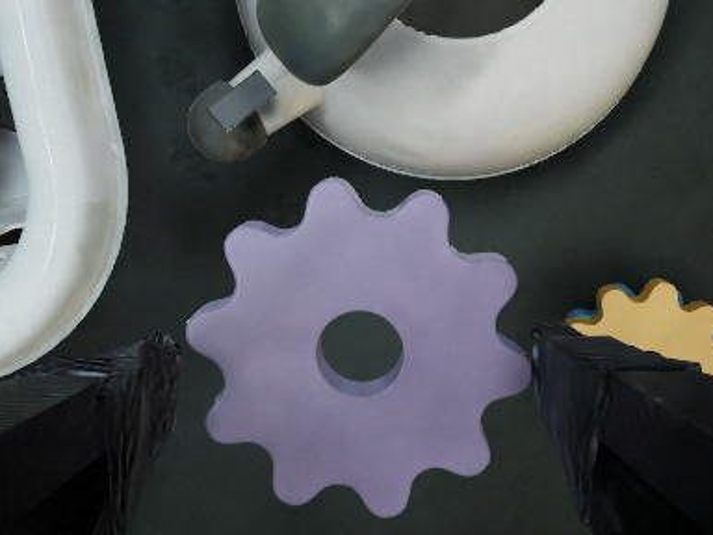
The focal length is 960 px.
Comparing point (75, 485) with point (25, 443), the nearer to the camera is point (25, 443).
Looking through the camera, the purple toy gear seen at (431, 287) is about 14.3 cm away.
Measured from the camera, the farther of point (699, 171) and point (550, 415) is point (699, 171).
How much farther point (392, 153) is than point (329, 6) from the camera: 8.0 cm.
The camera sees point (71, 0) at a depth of 19.1 cm.
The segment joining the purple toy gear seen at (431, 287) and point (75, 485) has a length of 5.7 cm.
